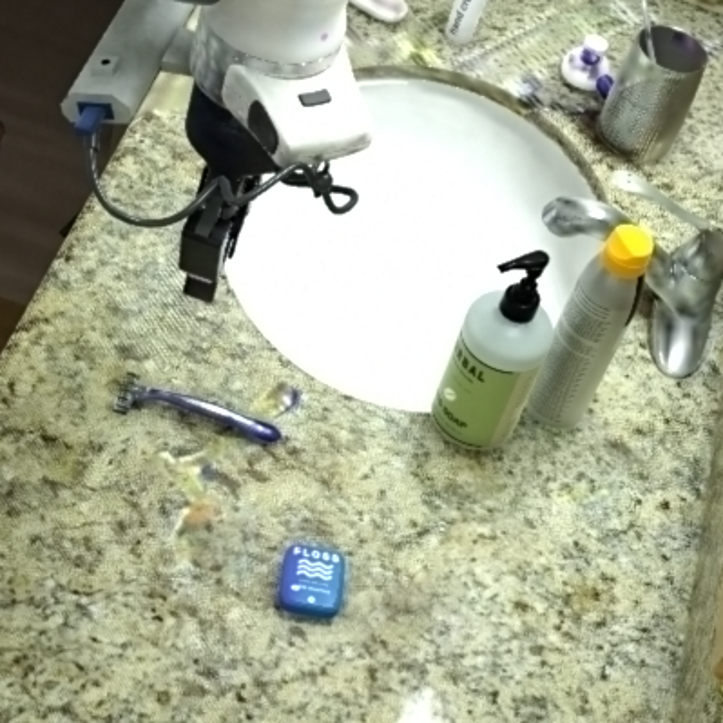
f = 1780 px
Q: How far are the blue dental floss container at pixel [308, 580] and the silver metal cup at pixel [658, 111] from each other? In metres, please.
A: ~0.60 m.
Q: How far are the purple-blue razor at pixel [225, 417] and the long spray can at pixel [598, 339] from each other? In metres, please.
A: ~0.28 m.
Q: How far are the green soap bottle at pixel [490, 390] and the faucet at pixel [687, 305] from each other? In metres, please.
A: ~0.26 m.
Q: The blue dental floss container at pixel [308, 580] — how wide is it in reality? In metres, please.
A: ~0.04 m.
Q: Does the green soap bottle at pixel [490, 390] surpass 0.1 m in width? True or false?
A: False.
